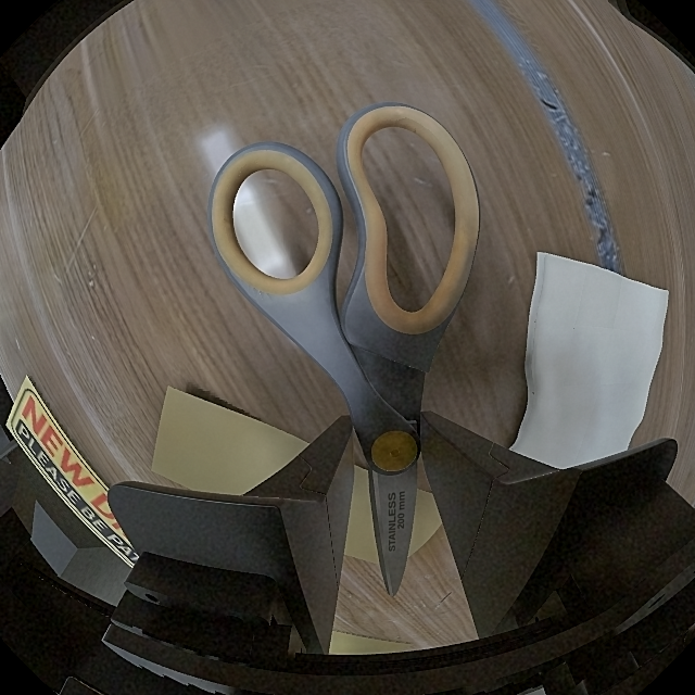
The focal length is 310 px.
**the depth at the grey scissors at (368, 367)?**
Roughly 95 mm.

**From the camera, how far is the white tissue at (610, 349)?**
Estimated at 154 mm.

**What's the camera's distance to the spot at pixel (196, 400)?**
Around 149 mm.

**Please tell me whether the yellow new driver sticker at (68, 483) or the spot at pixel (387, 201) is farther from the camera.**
The yellow new driver sticker at (68, 483), I'd say.

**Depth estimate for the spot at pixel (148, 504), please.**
Its depth is about 32 mm.

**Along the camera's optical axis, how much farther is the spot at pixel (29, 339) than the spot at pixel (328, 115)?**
By about 27 mm.

